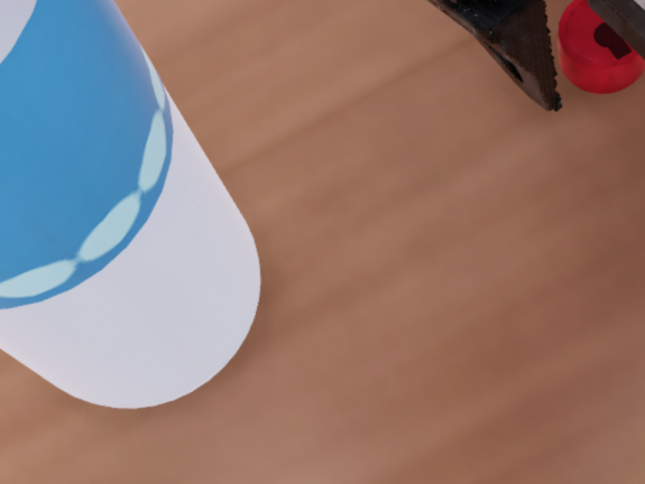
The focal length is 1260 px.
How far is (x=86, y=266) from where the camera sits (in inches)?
12.85

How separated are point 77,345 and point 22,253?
0.067 m

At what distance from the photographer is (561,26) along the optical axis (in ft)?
1.447

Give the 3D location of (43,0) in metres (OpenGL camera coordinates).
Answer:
(-0.056, 0.049, -0.259)

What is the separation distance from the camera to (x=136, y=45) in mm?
323

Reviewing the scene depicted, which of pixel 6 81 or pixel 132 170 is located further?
pixel 132 170

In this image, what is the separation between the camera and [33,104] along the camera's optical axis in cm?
26.8

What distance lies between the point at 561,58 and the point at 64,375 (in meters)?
0.204

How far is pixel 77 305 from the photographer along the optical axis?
0.342 m

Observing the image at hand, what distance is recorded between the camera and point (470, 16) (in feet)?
1.227

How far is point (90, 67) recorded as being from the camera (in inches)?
11.21

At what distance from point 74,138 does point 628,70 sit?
0.223 metres

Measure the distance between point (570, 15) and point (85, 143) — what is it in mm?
213

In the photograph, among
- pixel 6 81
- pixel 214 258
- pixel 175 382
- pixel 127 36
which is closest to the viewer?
pixel 6 81

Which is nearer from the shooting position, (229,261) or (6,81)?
(6,81)

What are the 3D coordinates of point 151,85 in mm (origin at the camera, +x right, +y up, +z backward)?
(-44, 40, -329)

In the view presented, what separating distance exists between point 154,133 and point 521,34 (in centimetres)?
12.0

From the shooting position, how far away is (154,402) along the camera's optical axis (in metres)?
0.432

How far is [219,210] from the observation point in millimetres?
390

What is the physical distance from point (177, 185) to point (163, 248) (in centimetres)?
1.8

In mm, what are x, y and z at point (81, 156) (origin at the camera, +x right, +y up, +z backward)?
(-55, 20, -293)

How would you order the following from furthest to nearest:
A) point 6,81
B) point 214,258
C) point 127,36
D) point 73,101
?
point 214,258
point 127,36
point 73,101
point 6,81

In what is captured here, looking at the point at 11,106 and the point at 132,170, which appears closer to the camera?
the point at 11,106
